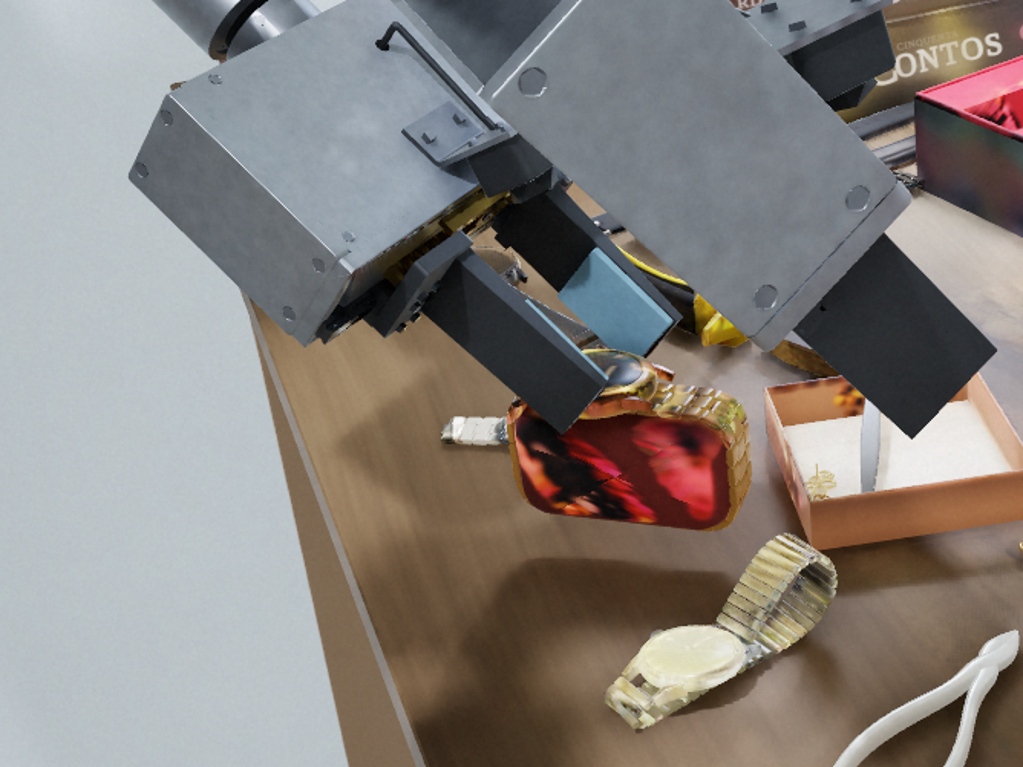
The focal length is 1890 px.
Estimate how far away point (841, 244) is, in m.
0.38
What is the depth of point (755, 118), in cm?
35.7
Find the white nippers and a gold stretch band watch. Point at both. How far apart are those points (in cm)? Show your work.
White nippers: pixel (882, 729), depth ≈ 59.0 cm
Gold stretch band watch: pixel (670, 663), depth ≈ 61.2 cm
Offset across the image ≈ 6.9 cm
Depth offset = 61.2 - 59.0 = 2.2 cm
Distance = sqrt(offset across the image^2 + depth offset^2) = sqrt(6.9^2 + 2.2^2) = 7.2 cm
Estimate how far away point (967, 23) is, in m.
1.05
